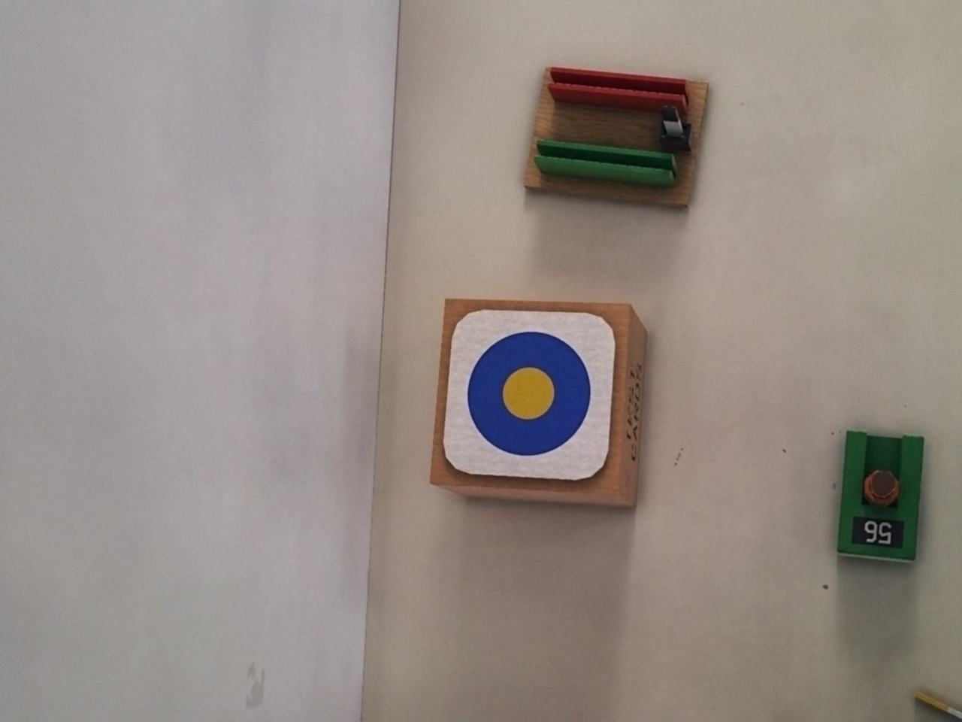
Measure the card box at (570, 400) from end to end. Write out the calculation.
Physical size ~ 15.9 cm
Edges: (437, 393), (642, 405)
Size in the image = sqrt((642 - 437)**2 + (405 - 393)**2) = 205 px
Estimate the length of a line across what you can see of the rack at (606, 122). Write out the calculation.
Physical size ~ 13.7 cm
Edges: (534, 125), (698, 144)
Size in the image = sqrt((698 - 534)**2 + (144 - 125)**2) = 165 px
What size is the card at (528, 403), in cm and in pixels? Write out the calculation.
Physical size ~ 12.2 cm
Edges: (524, 476), (534, 311)
Size in the image = sqrt((534 - 524)**2 + (476 - 311)**2) = 165 px
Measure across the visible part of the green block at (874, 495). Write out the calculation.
Physical size ~ 5.6 cm
Edges: (841, 492), (919, 499)
Size in the image = sqrt((919 - 841)**2 + (499 - 492)**2) = 78 px
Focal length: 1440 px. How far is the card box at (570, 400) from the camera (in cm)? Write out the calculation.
Distance from the camera = focal length * physical size / size in the image = 1440 * 15.9 / 205 = 111.7 cm
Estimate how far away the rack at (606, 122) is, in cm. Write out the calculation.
Distance from the camera = focal length * physical size / size in the image = 1440 * 13.7 / 165 = 119.6 cm
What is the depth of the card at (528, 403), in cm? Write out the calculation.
Distance from the camera = focal length * physical size / size in the image = 1440 * 12.2 / 165 = 106.5 cm
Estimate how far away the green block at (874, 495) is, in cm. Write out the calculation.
Distance from the camera = focal length * physical size / size in the image = 1440 * 5.6 / 78 = 103.4 cm
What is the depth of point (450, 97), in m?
1.227
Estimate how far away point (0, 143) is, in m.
0.649
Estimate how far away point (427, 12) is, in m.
1.247
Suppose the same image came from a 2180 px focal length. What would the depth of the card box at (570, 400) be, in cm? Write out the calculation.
Distance from the camera = focal length * physical size / size in the image = 2180 * 15.9 / 205 = 169.1 cm
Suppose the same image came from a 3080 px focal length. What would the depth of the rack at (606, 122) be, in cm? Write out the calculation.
Distance from the camera = focal length * physical size / size in the image = 3080 * 13.7 / 165 = 255.7 cm
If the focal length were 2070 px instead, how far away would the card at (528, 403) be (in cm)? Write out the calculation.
Distance from the camera = focal length * physical size / size in the image = 2070 * 12.2 / 165 = 153.1 cm
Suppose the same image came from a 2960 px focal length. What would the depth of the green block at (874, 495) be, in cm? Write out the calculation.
Distance from the camera = focal length * physical size / size in the image = 2960 * 5.6 / 78 = 212.5 cm
